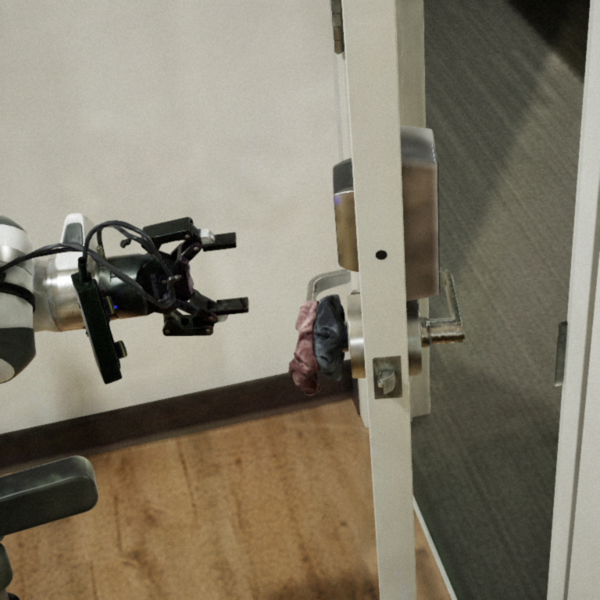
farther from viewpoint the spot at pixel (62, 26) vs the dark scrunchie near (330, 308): the spot at pixel (62, 26)
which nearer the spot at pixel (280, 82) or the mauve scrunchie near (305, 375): the mauve scrunchie near (305, 375)
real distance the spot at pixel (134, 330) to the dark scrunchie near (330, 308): 1.19 metres
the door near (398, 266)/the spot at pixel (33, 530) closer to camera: the door near (398, 266)
